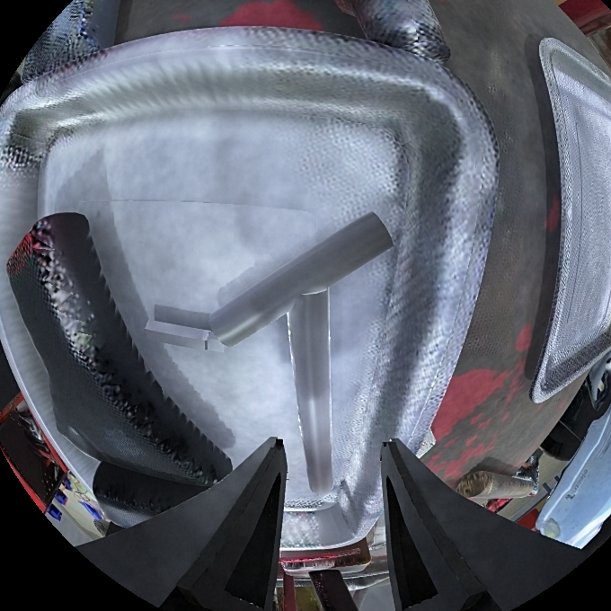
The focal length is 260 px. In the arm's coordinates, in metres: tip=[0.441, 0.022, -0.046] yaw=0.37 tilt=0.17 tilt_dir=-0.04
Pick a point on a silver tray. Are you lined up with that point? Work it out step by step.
Silver tray: at (600, 164)
Spot straight below the gripper: (320, 383)
Offset right in the picture ≈ 0.242 m
Offset up in the picture ≈ 0.135 m
Picture right, in the arm's axes = (cos(yaw), sin(yaw)) = (cos(0.37), sin(0.37)) = (0.932, 0.362)
Picture up, in the arm's axes = (-sin(yaw), cos(yaw)) = (-0.362, 0.932)
Move = offset right × picture right + offset up × picture up = 0.242 × (0.932, 0.362) + 0.135 × (-0.362, 0.932) = (0.177, 0.213) m
New position = tip + move = (0.441, 0.022) + (0.177, 0.213) = (0.618, 0.235) m
Distance to move = √(0.177² + 0.213²) = 0.277 m
Lined up (within 0.02 m)? 0.277 ≥ 0.02, so no
